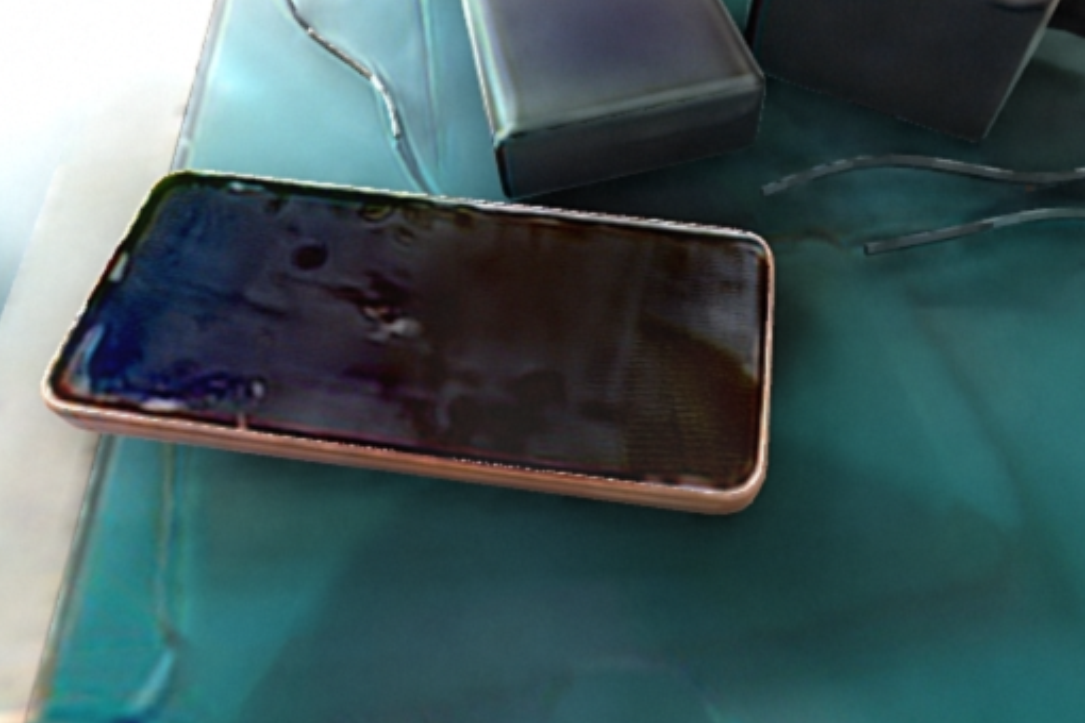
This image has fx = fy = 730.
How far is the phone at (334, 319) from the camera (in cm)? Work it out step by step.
True span ≈ 16.1 cm
Opposite edges: (93, 288), (770, 377)
Span in pixels = √((770 − 93)² + (377 − 288)²) = 683 px
Depth = focal length × true span / span in pixels = 730 × 16.1 / 683 = 17.2 cm
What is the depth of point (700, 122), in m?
0.197
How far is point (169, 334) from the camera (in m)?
0.167
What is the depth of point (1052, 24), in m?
0.208
